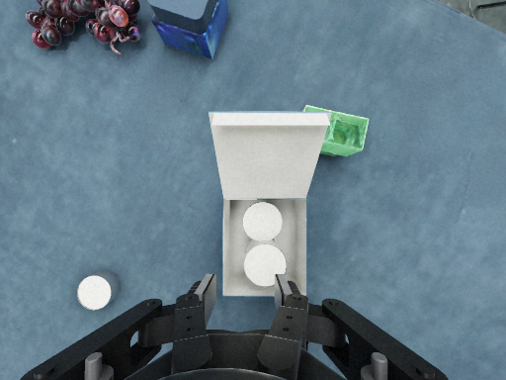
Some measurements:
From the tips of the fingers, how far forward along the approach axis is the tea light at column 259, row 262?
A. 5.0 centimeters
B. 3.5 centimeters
B

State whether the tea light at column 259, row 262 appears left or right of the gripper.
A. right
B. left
A

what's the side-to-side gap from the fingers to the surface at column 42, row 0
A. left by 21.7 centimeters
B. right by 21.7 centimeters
A

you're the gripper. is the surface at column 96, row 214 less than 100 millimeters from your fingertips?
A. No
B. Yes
A

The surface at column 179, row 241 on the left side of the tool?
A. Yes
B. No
A

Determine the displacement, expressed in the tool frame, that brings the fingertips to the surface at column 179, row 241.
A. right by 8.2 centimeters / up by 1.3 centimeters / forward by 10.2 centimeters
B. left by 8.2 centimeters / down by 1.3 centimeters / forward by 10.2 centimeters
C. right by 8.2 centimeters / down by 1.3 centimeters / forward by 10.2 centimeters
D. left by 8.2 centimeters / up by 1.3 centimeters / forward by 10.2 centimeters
D

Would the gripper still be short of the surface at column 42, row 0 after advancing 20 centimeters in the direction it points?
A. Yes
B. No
B

